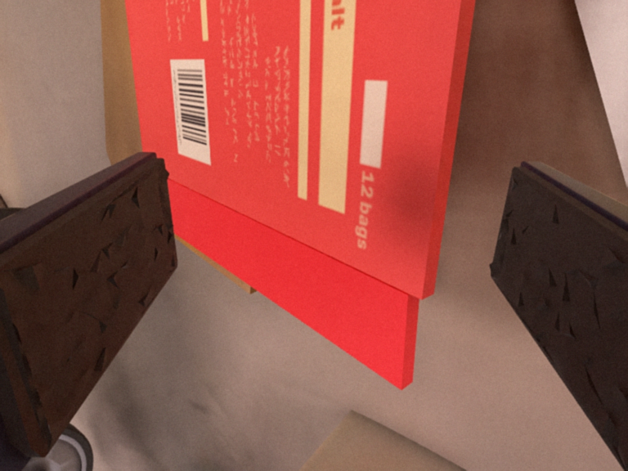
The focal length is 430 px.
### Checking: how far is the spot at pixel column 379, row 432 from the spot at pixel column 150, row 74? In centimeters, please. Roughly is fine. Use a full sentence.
The spot at pixel column 379, row 432 and the spot at pixel column 150, row 74 are 25cm apart.

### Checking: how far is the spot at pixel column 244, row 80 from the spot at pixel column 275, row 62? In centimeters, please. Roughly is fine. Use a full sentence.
The spot at pixel column 244, row 80 and the spot at pixel column 275, row 62 are 2cm apart.

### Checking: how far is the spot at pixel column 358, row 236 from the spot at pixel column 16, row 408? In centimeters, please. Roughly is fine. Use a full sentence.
The spot at pixel column 358, row 236 and the spot at pixel column 16, row 408 are 11cm apart.

